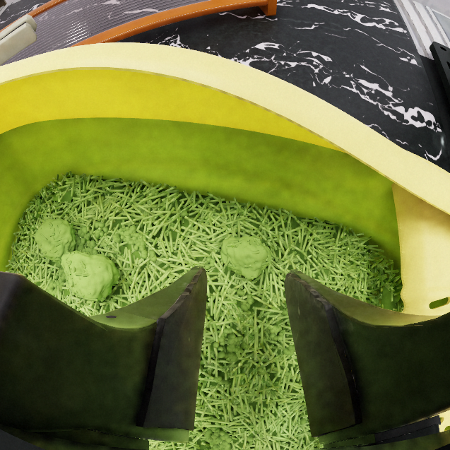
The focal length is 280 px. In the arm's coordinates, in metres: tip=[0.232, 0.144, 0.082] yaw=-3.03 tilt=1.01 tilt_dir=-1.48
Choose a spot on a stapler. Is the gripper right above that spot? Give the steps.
Stapler: pixel (0, 50)
Where the gripper would land: (246, 270)
Error right in the image ≈ -0.290 m
Error up in the image ≈ 0.243 m
Image right, in the arm's axes = (cos(yaw), sin(yaw)) = (cos(-3.03), sin(-3.03)) = (-0.994, -0.111)
Image up, in the arm's axes = (-sin(yaw), cos(yaw)) = (0.111, -0.994)
Move = error right × image right + error up × image up = -0.290 × (-0.994, -0.111) + 0.243 × (0.111, -0.994) = (0.315, -0.209) m
New position = tip + move = (0.232, 0.144) + (0.315, -0.209) = (0.547, -0.065) m
Distance to move = √(0.315² + (-0.209)²) = 0.378 m
Lined up (within 0.02 m)? 0.378 ≥ 0.02, so no
